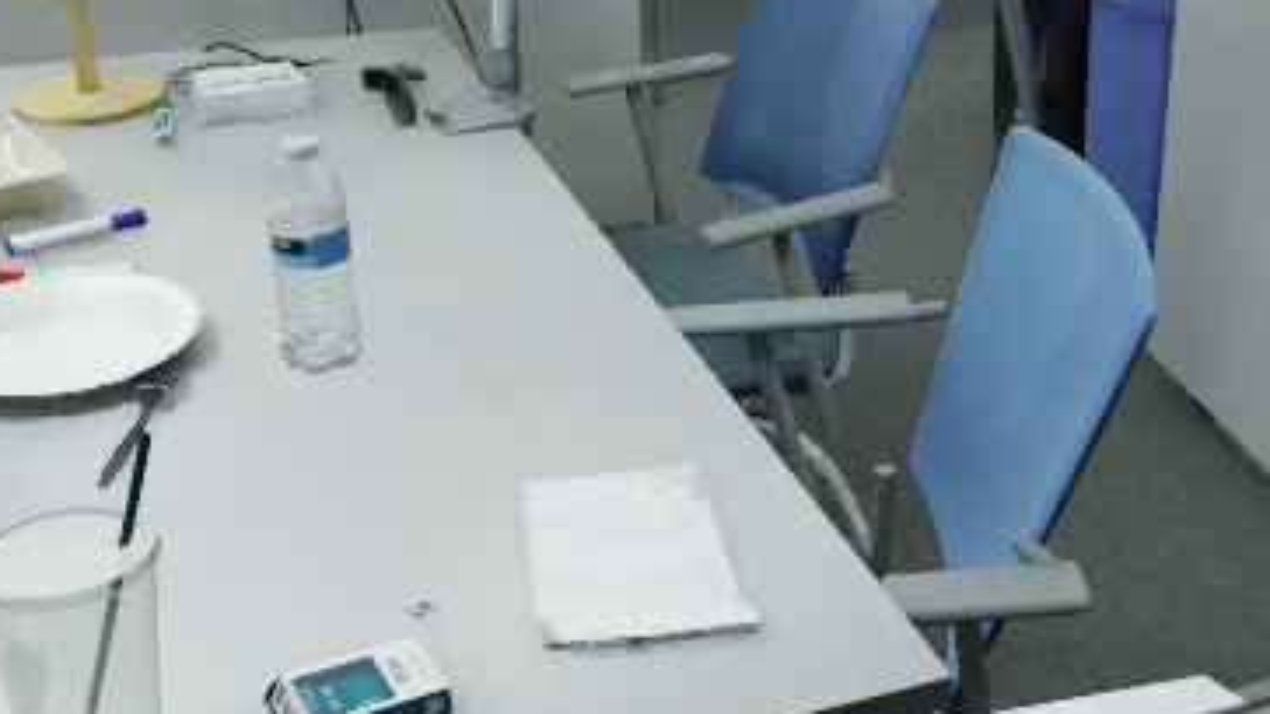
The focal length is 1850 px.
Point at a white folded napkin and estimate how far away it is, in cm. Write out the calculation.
Location: (589, 537)
Edge pixels: (532, 567), (724, 549)
Apparent span = √((724 − 532)² + (567 − 549)²) = 193 px
Physical span ≈ 13.2 cm
Depth = focal length × physical span / apparent span = 1850 × 13.2 / 193 = 126.5 cm
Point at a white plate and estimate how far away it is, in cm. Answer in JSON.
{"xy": [103, 327], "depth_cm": 159.4}
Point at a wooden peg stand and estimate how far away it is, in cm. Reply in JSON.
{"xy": [110, 96], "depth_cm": 210.2}
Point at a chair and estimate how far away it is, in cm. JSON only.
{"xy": [977, 435], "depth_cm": 169.9}
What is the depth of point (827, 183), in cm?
229.0
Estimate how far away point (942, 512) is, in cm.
174.3
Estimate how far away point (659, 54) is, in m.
3.152
